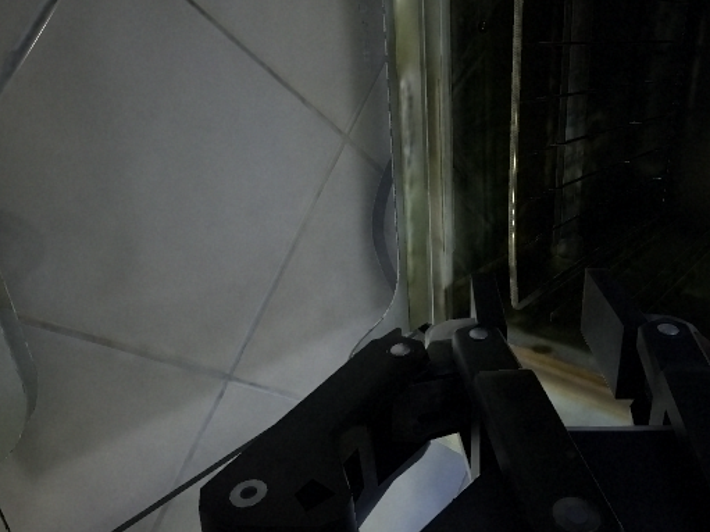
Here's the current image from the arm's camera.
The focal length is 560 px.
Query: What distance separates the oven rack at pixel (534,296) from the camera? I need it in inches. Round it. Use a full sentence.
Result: The camera sees the oven rack at pixel (534,296) at a depth of 10 in.
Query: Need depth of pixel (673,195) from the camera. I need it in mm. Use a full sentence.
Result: The estimated depth of pixel (673,195) from the camera is 347 mm.
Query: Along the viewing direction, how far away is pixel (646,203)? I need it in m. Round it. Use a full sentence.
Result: The range from the camera to pixel (646,203) is 0.36 m.
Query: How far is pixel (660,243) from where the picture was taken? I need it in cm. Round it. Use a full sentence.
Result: The estimated depth of pixel (660,243) from the camera is 33 cm.
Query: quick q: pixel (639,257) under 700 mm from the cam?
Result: Yes
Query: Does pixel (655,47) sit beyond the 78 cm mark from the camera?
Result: No
